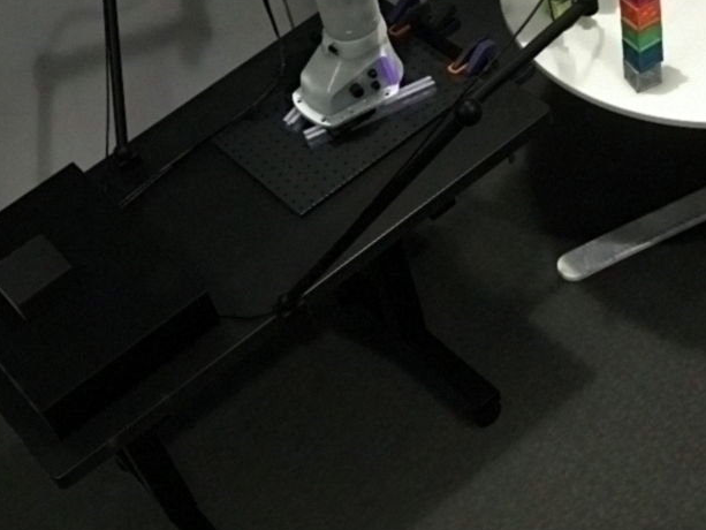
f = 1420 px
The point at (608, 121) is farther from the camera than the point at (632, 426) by 0.61 metres.
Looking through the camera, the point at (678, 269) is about 3.41 metres away.
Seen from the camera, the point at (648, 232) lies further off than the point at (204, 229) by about 0.79 metres.
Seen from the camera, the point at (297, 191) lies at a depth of 2.68 metres.
